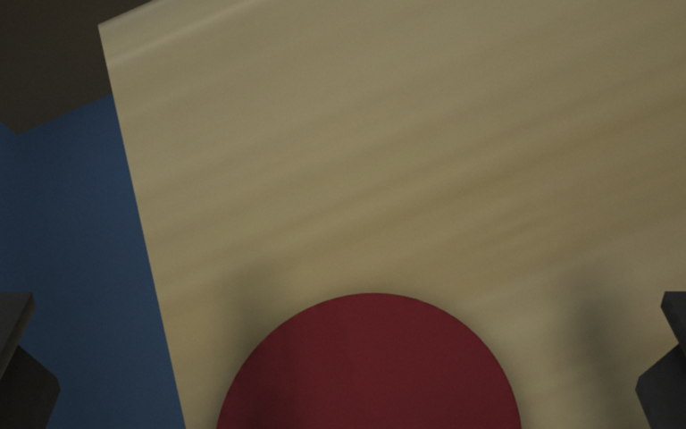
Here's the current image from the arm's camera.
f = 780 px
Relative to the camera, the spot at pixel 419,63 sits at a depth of 28.3 cm.
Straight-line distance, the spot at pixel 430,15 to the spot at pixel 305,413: 15.1 cm.
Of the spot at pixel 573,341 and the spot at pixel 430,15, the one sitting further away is the spot at pixel 430,15.
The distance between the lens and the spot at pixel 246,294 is 26.2 cm.
